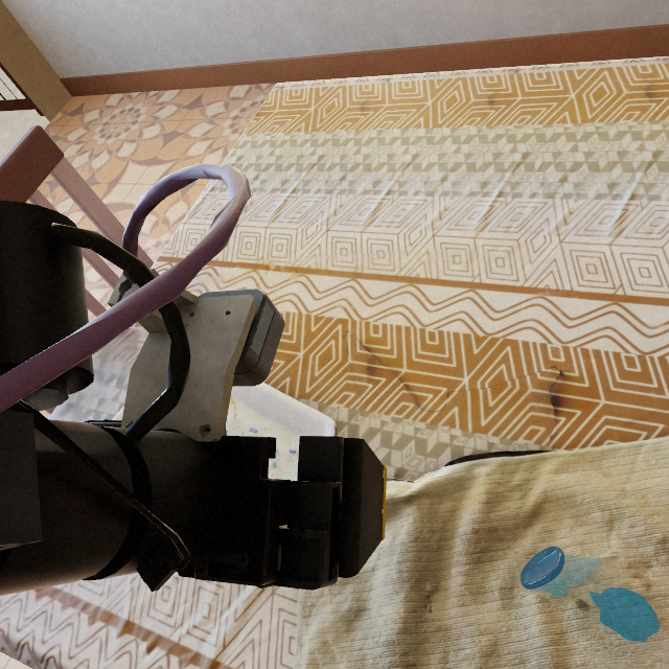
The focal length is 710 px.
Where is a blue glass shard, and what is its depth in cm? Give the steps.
Pixel: (630, 615)
Edges: (612, 629), (635, 592)
Apparent size = √((635 - 612)² + (629 - 592)²) = 44 px
Physical size ≈ 3.2 cm
Distance = focal length × physical size / apparent size = 710 × 3.2 / 44 = 51.6 cm
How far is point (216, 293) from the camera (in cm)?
34.4
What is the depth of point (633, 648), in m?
0.510
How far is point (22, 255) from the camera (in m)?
0.236
